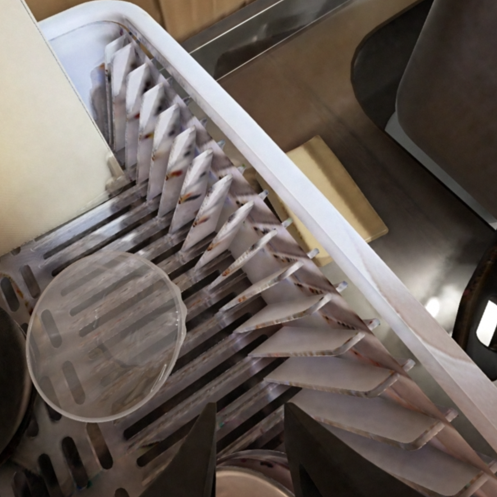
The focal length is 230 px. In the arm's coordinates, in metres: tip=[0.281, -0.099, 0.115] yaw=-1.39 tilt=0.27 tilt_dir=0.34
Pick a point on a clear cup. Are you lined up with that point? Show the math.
Clear cup: pixel (83, 325)
Spot straight below the gripper: (239, 346)
Offset right in the image ≈ -0.105 m
Offset up in the image ≈ 0.019 m
Image right, in the arm's axes = (cos(yaw), sin(yaw)) = (cos(-1.39), sin(-1.39)) = (0.180, -0.984)
Image up, in the arm's axes = (-sin(yaw), cos(yaw)) = (0.984, 0.180)
Move = offset right × image right + offset up × image up = -0.105 × (0.180, -0.984) + 0.019 × (0.984, 0.180) = (0.000, 0.107) m
New position = tip + move = (0.281, -0.099) + (0.000, 0.107) = (0.281, 0.008) m
Distance to move = √(0.000² + 0.107²) = 0.107 m
Lined up (within 0.02 m)? 0.107 ≥ 0.02, so no
